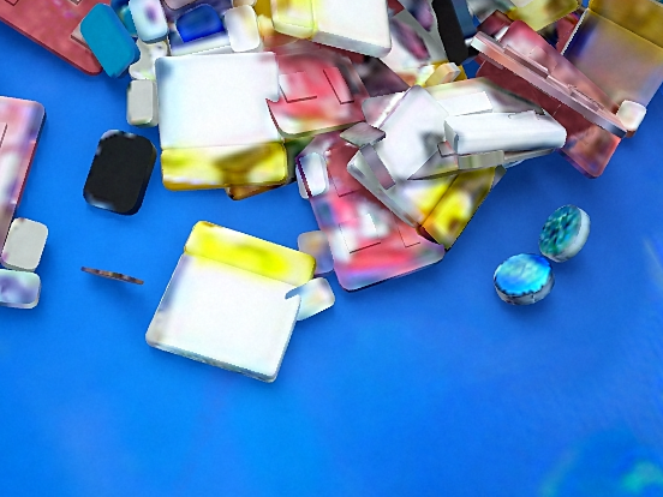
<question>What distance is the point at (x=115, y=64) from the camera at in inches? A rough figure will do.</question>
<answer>I'd estimate 5 inches.</answer>
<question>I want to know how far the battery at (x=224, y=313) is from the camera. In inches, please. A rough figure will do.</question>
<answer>Around 4 inches.</answer>
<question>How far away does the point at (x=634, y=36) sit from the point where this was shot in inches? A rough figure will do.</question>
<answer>5 inches.</answer>
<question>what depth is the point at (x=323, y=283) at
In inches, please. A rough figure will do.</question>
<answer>Approximately 4 inches.</answer>
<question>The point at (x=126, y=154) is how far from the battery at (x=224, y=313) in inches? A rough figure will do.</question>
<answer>I'd say 1 inch.</answer>
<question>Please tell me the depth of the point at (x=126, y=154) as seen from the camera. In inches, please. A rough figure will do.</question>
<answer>5 inches from the camera.</answer>
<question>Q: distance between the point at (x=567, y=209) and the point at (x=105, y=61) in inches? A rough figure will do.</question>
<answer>I'd say 3 inches.</answer>
